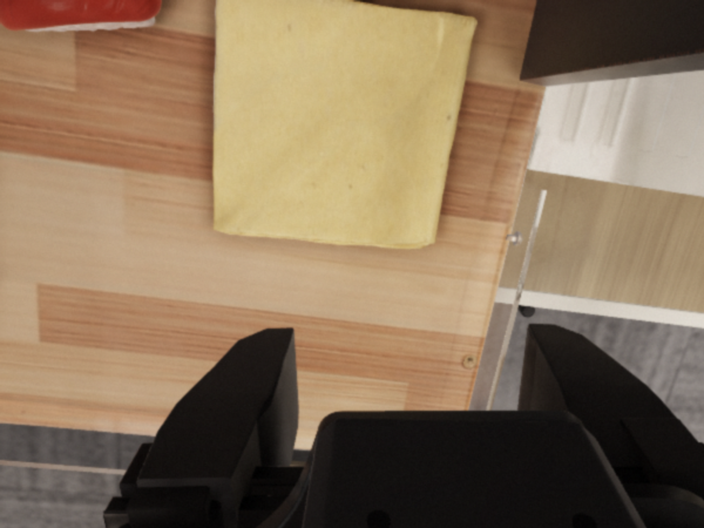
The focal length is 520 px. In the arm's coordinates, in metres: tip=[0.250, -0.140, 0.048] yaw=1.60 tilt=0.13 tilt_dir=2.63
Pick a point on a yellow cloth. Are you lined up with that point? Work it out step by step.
Yellow cloth: at (305, 103)
Where the gripper would land: (375, 241)
Offset right in the picture ≈ -0.029 m
Offset up in the picture ≈ 0.061 m
Picture right, in the arm's axes = (cos(yaw), sin(yaw)) = (cos(1.60), sin(1.60)) = (-0.029, 1.000)
Picture up, in the arm's axes = (-sin(yaw), cos(yaw)) = (-1.000, -0.029)
Move = offset right × picture right + offset up × picture up = -0.029 × (-0.029, 1.000) + 0.061 × (-1.000, -0.029) = (-0.060, -0.031) m
Goal = tip + move = (0.250, -0.140) + (-0.060, -0.031) = (0.190, -0.171) m
Length of the move = √((-0.060)² + (-0.031)²) = 0.068 m
Lined up (within 0.02 m)? 0.068 ≥ 0.02, so no
